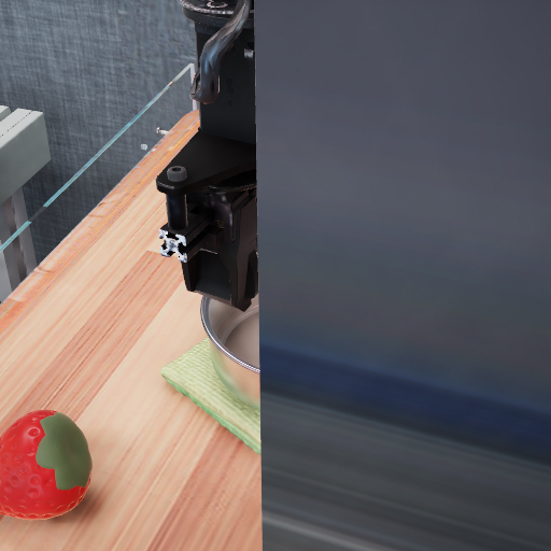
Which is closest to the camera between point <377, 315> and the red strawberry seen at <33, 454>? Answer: point <377, 315>
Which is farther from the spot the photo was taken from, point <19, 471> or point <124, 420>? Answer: point <124, 420>
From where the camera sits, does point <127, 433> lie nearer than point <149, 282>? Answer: Yes
